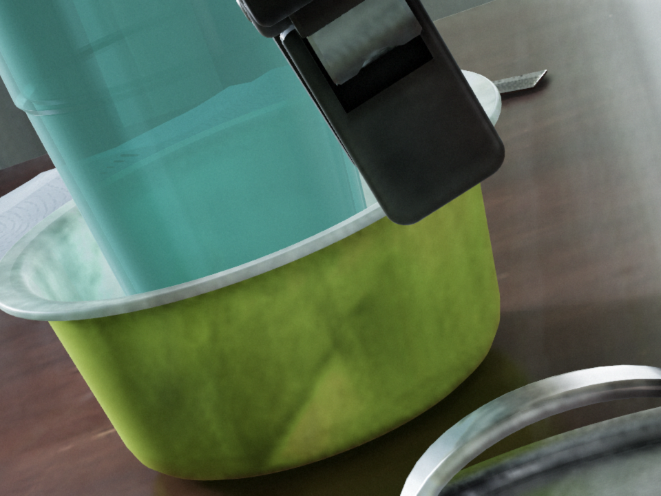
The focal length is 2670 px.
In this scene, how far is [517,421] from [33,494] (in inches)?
9.75

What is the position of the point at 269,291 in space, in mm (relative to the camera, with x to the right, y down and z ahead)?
(-14, 10, 601)

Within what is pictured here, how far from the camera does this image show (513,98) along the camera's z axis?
89.3 cm

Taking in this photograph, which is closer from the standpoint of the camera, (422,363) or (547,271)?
(422,363)

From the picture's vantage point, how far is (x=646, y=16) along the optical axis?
0.935 m

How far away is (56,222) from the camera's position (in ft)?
2.256

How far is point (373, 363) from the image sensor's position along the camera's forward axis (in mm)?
615

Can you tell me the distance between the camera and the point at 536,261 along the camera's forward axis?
0.718m

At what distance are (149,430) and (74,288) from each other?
61 millimetres

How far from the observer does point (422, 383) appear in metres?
0.623

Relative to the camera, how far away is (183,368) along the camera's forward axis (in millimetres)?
613

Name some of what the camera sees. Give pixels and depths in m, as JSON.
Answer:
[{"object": "silver cutlery handle", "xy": [502, 85], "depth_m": 0.902}, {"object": "lime green bowl", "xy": [236, 381], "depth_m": 0.612}]

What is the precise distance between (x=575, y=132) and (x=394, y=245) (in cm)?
22.7

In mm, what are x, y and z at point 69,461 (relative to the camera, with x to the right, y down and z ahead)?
(-68, 56, 698)

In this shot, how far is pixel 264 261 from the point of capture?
58.9cm

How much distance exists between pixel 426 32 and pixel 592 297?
262 mm

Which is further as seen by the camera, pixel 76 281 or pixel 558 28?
pixel 558 28

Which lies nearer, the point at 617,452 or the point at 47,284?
the point at 617,452
